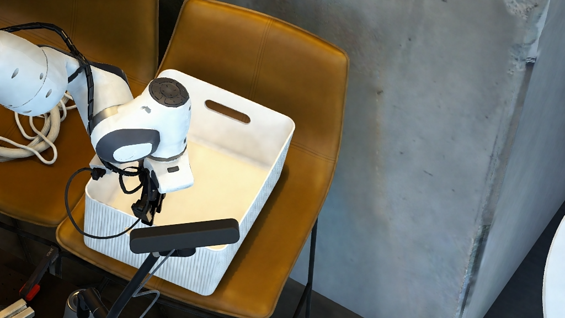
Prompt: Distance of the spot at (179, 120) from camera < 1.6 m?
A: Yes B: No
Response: B

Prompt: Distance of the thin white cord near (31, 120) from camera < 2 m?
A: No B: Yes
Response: A

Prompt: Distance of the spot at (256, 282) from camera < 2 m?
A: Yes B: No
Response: B

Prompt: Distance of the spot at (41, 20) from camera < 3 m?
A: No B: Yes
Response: A

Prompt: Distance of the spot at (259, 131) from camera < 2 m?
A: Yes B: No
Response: B

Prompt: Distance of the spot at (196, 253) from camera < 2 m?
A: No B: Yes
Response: A

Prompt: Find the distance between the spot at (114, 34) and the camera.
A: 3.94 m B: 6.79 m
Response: A

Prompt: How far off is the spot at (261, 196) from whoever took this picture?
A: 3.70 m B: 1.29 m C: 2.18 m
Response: A

